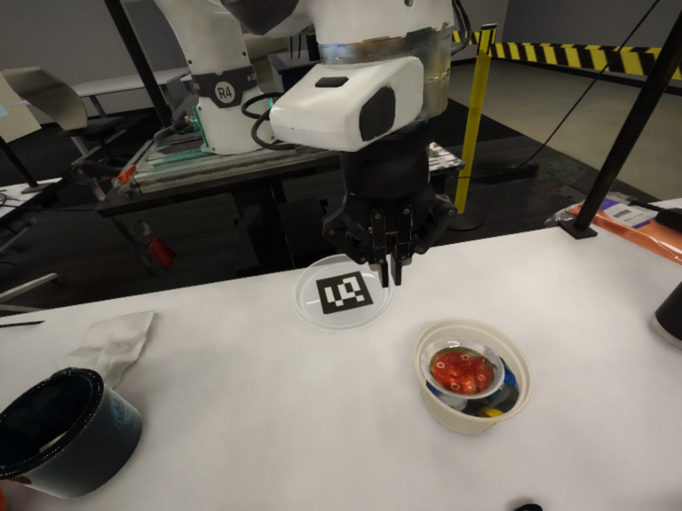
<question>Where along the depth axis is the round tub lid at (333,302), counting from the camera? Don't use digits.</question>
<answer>Three hundred twenty millimetres.</answer>
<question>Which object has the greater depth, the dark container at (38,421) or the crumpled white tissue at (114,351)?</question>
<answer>The crumpled white tissue.</answer>
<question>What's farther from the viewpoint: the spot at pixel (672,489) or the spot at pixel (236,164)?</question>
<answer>The spot at pixel (236,164).</answer>
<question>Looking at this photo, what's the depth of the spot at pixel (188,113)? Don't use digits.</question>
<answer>One thousand one hundred forty-six millimetres.</answer>
